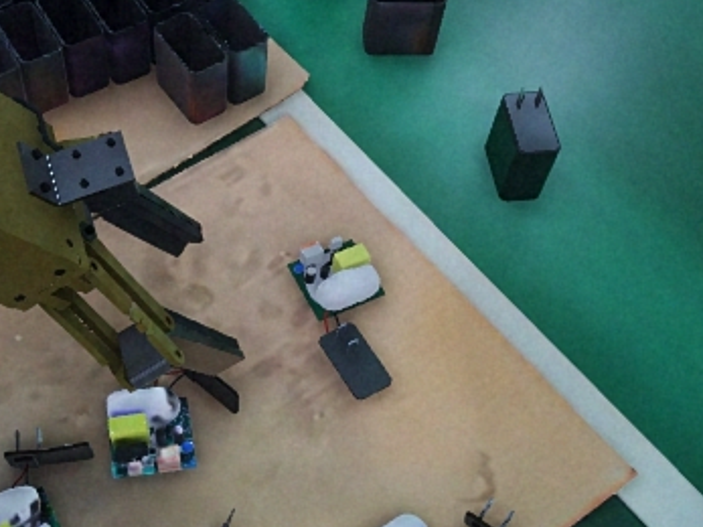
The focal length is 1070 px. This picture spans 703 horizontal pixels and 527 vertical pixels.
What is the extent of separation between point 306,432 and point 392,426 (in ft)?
0.169

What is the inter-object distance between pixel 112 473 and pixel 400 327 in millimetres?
202

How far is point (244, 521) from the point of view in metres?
0.604

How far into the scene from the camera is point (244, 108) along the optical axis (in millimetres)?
769

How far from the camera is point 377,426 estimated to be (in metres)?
0.646

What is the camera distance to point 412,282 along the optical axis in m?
0.704

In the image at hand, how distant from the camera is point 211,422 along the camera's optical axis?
635 millimetres

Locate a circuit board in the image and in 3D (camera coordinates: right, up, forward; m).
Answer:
[154, 422], at (-0.114, -0.093, 0.616)

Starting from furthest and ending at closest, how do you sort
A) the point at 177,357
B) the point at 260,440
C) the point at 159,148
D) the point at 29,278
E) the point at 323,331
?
1. the point at 159,148
2. the point at 323,331
3. the point at 260,440
4. the point at 177,357
5. the point at 29,278

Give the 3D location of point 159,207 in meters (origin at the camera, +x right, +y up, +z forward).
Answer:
(-0.103, 0.030, 0.570)

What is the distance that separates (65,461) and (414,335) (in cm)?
22.9

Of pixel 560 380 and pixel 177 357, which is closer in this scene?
pixel 177 357

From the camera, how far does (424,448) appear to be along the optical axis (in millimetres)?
642

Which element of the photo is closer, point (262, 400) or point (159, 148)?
point (262, 400)

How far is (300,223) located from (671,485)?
281mm

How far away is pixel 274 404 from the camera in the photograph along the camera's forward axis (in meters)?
0.646

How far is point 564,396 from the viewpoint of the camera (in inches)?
26.62

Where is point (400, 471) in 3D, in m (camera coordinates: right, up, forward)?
(0.029, -0.122, 0.633)
